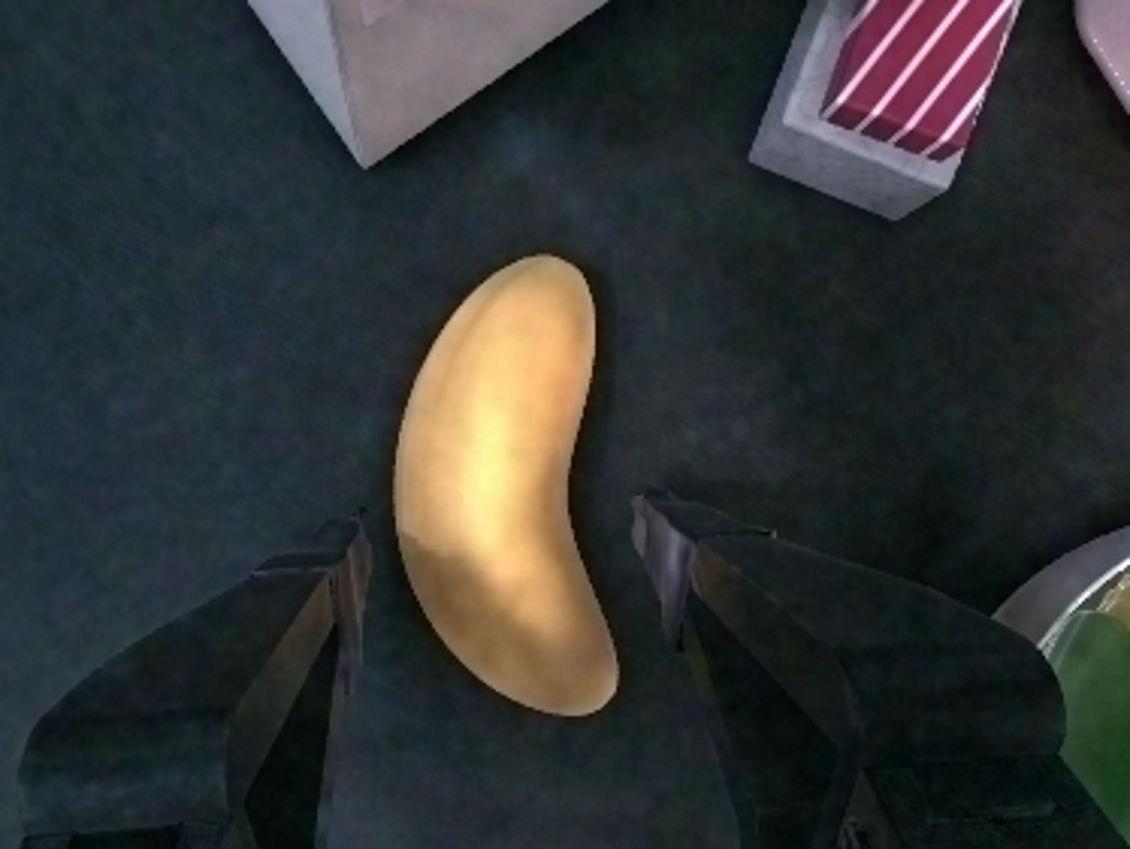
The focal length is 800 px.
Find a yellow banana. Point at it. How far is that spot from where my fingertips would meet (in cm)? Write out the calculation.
Where the fingertips would meet: pixel (499, 516), depth ≈ 15.2 cm
Yellow banana: pixel (500, 497), depth ≈ 13.9 cm
Forward = object depth − fingertip depth = 13.9 − 15.2 = -1.3 cm
Right of the fingertips ≈ 0.0 cm
Down from the fingertips ≈ -0.3 cm
Total distance = √(forward² + right² + down²) = √((-1.3)² + 0.0² + (-0.3)²) = 1.3 cm
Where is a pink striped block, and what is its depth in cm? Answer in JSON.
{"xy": [904, 16], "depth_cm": 14.3}
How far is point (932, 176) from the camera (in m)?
0.154
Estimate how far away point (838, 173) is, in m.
0.163
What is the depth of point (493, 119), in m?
0.170
